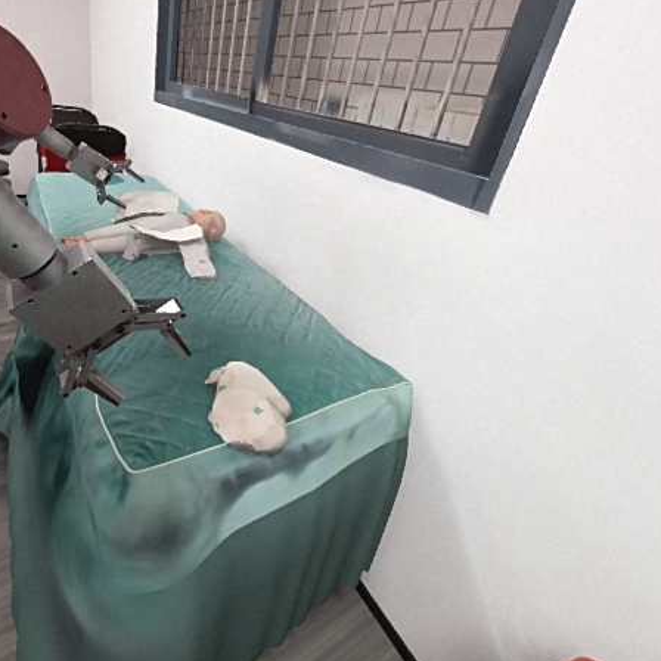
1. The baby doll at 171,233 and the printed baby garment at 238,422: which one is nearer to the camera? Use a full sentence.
Comparing the baby doll at 171,233 with the printed baby garment at 238,422, the nearer to the camera is the printed baby garment.
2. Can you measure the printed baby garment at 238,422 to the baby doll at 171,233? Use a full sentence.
The direct distance between the printed baby garment at 238,422 and the baby doll at 171,233 works out to 69.6 cm.
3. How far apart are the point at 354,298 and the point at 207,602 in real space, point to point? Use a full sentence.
Taking depth into account, the point at 354,298 and the point at 207,602 are 63.8 cm apart.
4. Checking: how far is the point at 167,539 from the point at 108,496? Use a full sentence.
The direct distance between the point at 167,539 and the point at 108,496 works out to 9.5 cm.
